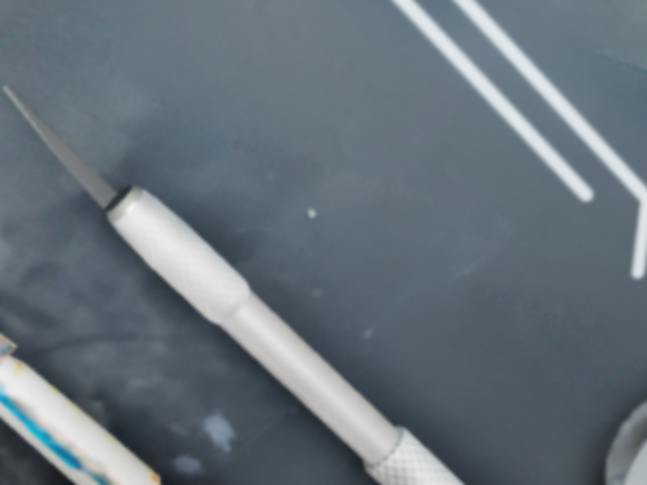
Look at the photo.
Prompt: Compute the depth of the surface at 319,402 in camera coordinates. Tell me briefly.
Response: 216 mm from the camera.

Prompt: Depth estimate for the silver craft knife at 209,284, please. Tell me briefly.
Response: Roughly 207 mm.

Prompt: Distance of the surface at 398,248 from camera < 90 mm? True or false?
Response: false

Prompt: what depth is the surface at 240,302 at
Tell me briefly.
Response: Somewhere near 209 mm.

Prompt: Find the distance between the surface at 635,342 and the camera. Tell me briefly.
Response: Roughly 226 mm from the viewpoint.

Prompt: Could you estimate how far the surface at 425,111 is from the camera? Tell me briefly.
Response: Its depth is about 211 mm.

